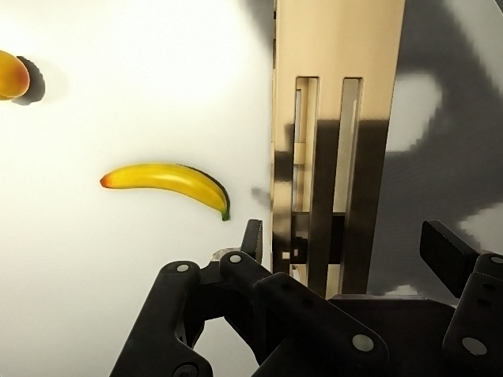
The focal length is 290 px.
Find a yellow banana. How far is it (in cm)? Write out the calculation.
Location: (129, 174)
Edge pixels: (116, 169), (226, 200)
Apparent span = sqrt((226 - 116)^2 + (200 - 169)^2) = 114 px
True span ≈ 15.4 cm
Distance from the camera = focal length * true span / apparent span = 290 * 15.4 / 114 = 39.2 cm
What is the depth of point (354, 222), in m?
0.149
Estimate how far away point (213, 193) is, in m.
0.405
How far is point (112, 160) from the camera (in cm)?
41.9
